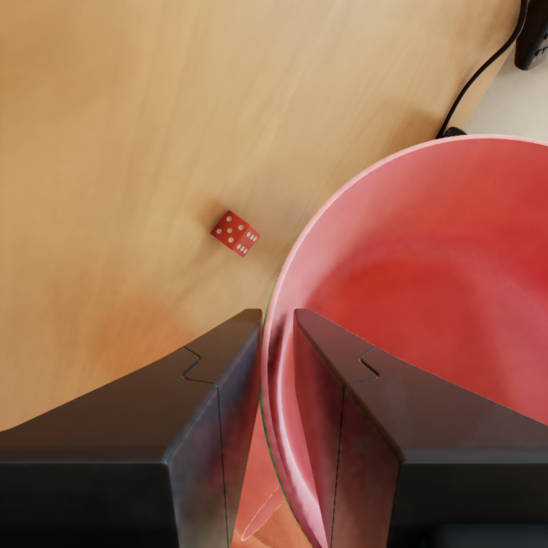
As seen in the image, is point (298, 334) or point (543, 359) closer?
point (298, 334)

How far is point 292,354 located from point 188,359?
7.0cm

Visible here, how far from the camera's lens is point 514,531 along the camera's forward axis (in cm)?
5.2

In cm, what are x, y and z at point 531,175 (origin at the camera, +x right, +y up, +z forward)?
(7.0, 2.7, 13.7)

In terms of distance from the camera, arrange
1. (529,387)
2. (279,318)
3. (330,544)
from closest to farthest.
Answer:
(330,544)
(279,318)
(529,387)

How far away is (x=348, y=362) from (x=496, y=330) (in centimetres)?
9.9

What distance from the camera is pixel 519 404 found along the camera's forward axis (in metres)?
0.150

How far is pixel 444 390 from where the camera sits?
2.58 inches

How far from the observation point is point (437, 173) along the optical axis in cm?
13.5

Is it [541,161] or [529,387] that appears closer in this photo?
[541,161]

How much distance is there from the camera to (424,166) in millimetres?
131

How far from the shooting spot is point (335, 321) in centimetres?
15.3

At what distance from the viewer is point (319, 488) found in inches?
3.60

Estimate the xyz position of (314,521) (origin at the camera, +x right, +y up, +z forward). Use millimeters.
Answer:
(8, -50, 102)

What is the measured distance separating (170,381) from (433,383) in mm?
36

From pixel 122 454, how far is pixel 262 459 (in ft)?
0.832

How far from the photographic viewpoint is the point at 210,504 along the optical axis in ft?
0.226
